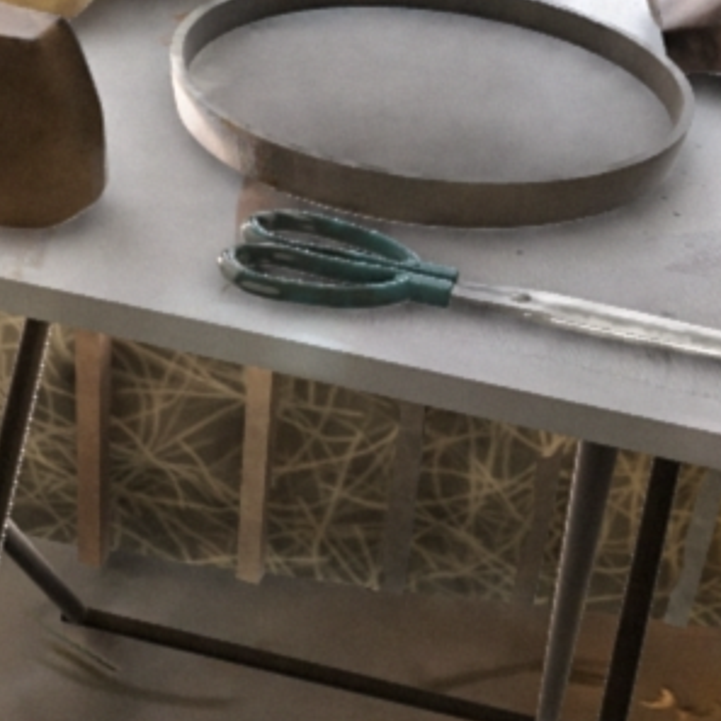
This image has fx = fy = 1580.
Please tell me the depth of the teal handled scissors @ (409,273) as seen from the camera. Measure in inches. Number only. 23.5
need distance point (71,615) to the teal handled scissors @ (409,273)
Measure in inches. Number only. 32.5
closer one? the shallow round grey disc @ (554,95) / point (430,190) point (430,190)
Tell me whether point (360,10) is closer to the camera than point (588,676). Reply YES or NO. YES.
How far apart are the shallow round grey disc @ (554,95) and point (430,190) in real space, point to point (inches)? Number only. 5.9
What is the distance between point (511,702) and point (588,676), measured point to point (inches)? Number only. 3.1
between point (542,523) and point (578,83) which is further from camera point (542,523)
